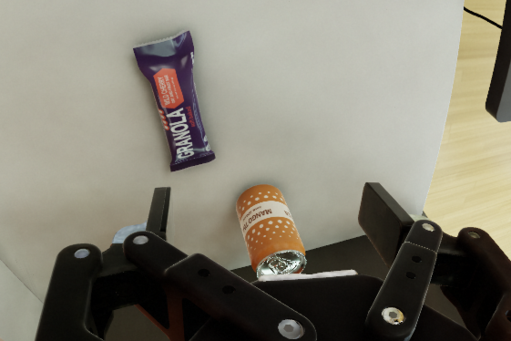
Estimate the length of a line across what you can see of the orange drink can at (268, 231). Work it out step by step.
Actual span ≈ 5.5 cm
Opposite edges: (244, 238), (294, 224)
Apparent span = √((294 − 244)² + (238 − 224)²) = 52 px
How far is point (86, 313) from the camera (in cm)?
9.1
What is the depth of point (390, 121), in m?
0.384
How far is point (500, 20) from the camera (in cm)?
108.8
